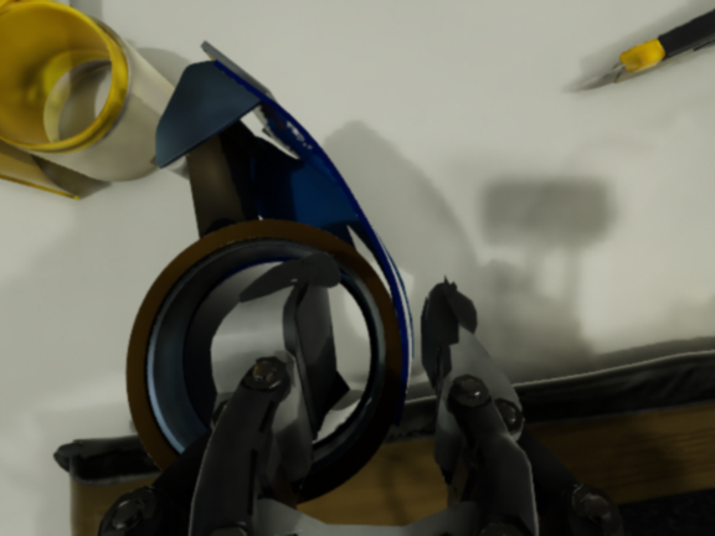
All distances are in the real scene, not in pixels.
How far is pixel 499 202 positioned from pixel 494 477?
0.192 metres

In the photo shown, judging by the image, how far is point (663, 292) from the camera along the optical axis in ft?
0.680

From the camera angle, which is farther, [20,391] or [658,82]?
[20,391]

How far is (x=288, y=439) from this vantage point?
0.089 meters

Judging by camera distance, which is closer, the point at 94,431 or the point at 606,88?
the point at 606,88

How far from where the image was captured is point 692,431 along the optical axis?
0.158 m

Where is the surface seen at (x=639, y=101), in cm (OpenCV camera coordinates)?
(18.9, -11.1, 21.3)

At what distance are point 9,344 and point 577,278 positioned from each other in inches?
14.33

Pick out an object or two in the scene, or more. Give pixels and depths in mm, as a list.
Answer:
- brown tape roll (173, 424): 121 mm
- blue tape dispenser (255, 175): 182 mm

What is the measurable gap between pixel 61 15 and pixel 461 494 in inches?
11.02

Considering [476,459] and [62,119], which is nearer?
[476,459]

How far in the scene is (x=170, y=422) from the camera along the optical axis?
0.396 feet

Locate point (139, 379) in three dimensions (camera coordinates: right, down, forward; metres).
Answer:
(-0.071, 0.037, 0.124)

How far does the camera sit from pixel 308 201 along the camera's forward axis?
0.575ft

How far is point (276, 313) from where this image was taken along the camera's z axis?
0.088 m

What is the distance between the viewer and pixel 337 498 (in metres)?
0.171

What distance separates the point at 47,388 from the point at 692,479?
0.371 m

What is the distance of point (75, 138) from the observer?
0.623ft
